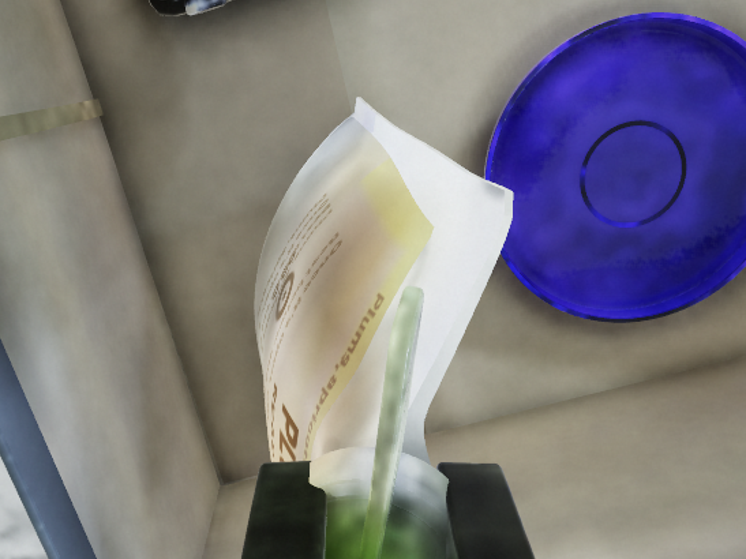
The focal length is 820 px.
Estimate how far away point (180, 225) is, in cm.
24.1
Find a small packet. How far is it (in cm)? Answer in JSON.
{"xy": [342, 257], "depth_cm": 11.2}
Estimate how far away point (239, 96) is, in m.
0.228
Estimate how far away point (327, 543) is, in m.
0.077
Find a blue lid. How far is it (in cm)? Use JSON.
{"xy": [649, 203], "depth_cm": 23.7}
